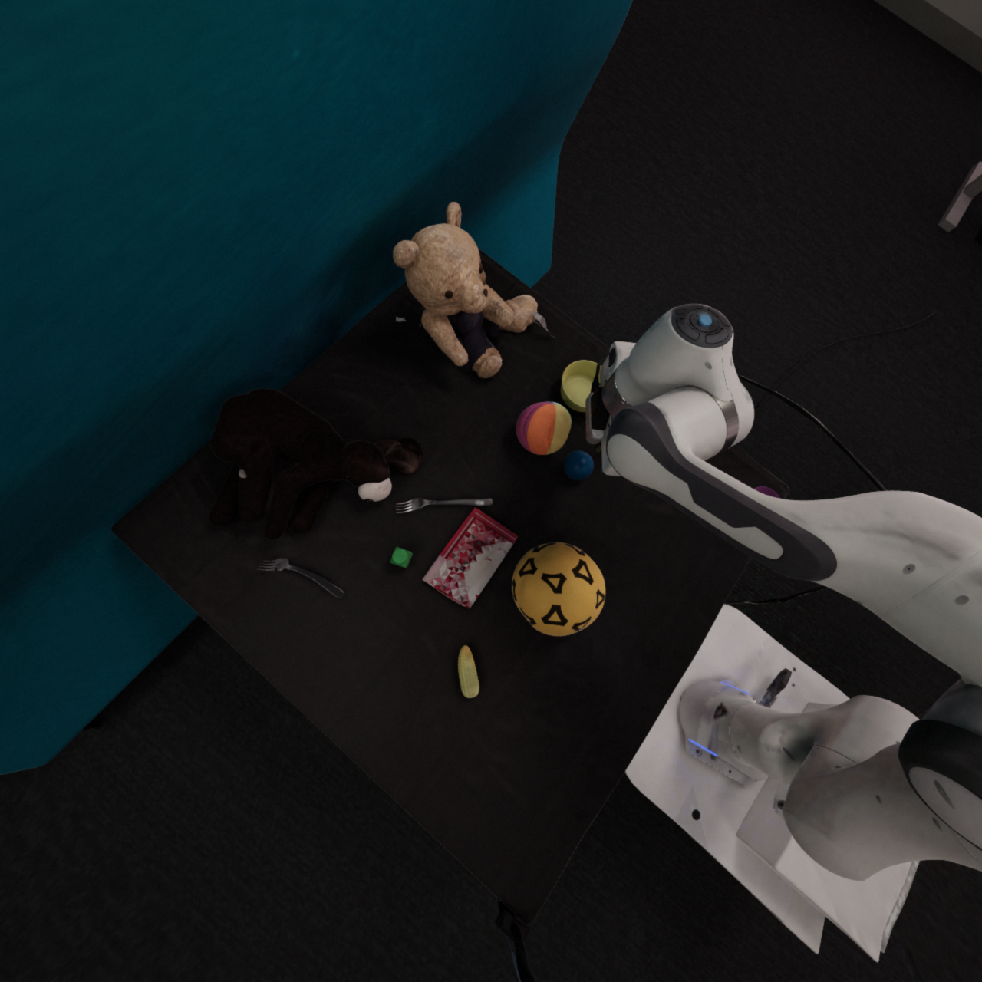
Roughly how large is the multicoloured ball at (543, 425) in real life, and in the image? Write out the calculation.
Physical size ≈ 10.6 cm
Edge pixels: (534, 453), (551, 402)
Size in pixels = √((551 - 534)² + (453 - 402)²) = 54 px
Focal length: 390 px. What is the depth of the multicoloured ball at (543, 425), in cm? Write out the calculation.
Distance = focal length × physical size / size in pixels = 390 × 10.6 / 54 = 76.6 cm
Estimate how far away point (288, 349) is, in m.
0.773
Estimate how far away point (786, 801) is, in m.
0.563
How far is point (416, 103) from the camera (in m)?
0.572
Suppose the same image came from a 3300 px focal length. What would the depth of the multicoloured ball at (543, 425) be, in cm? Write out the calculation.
Distance = focal length × physical size / size in pixels = 3300 × 10.6 / 54 = 647.8 cm
